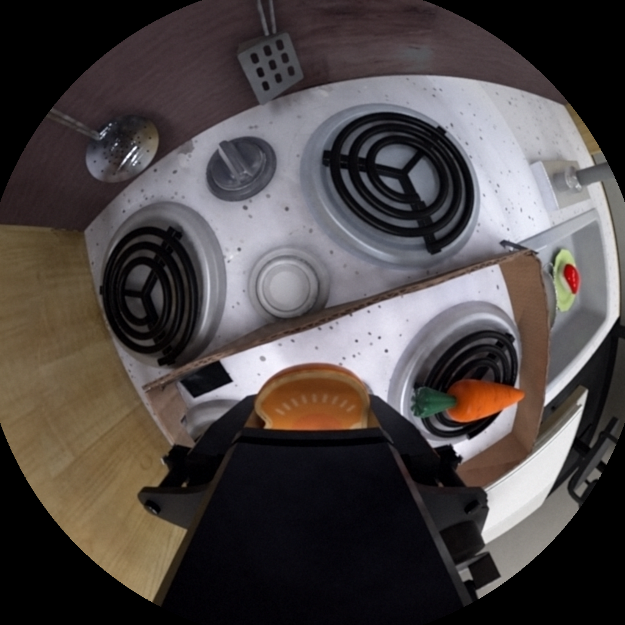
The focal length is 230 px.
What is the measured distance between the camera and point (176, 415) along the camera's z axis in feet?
0.474

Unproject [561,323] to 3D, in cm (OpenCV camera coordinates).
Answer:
(39.5, 1.7, 20.6)

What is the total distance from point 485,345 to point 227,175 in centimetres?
21.7

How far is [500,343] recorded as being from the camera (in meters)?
0.139

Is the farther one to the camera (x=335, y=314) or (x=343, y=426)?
(x=335, y=314)

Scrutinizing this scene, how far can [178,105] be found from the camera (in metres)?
0.088

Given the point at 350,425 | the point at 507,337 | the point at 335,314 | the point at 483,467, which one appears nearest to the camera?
the point at 350,425

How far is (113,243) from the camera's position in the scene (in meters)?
0.136

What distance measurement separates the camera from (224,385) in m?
0.161

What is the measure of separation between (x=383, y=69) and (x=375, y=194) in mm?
130

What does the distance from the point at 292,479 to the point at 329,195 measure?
0.470ft

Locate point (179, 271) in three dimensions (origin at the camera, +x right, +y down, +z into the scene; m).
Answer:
(-0.089, -0.027, 0.133)

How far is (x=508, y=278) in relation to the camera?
0.443 feet

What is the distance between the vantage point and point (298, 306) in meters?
0.140

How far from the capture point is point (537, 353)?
122 millimetres

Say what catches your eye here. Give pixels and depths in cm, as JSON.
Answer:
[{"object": "carrot", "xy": [473, 402], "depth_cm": 10.9}, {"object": "spatula", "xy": [274, 91], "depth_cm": 9.6}, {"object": "hanging metal strainer", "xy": [108, 173], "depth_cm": 8.8}, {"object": "cardboard fence", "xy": [261, 334], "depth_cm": 12.1}]

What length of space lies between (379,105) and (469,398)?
0.695 ft
